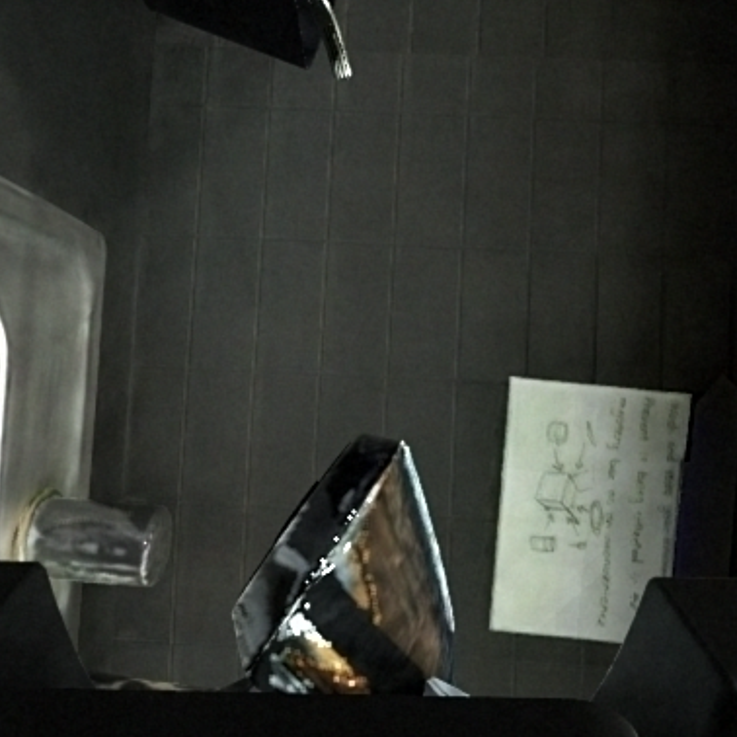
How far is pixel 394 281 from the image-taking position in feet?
1.483

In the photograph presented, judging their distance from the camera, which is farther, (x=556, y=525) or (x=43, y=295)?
(x=556, y=525)

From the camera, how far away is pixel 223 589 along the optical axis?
1.498 ft

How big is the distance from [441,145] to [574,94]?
0.103m

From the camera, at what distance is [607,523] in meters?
0.451

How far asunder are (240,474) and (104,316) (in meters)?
0.145

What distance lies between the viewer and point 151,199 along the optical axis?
454mm

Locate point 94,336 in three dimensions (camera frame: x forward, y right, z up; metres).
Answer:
(0.379, -0.167, 0.020)

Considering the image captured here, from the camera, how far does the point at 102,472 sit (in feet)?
1.371

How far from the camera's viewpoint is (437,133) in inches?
17.72

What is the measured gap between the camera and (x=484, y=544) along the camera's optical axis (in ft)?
1.488

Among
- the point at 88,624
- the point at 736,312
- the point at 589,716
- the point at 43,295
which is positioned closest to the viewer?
the point at 589,716

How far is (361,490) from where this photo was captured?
12.2 cm

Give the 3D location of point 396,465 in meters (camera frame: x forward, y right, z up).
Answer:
(0.130, 0.006, -0.019)

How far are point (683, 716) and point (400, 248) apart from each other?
0.423 m

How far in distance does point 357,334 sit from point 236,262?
0.103 m
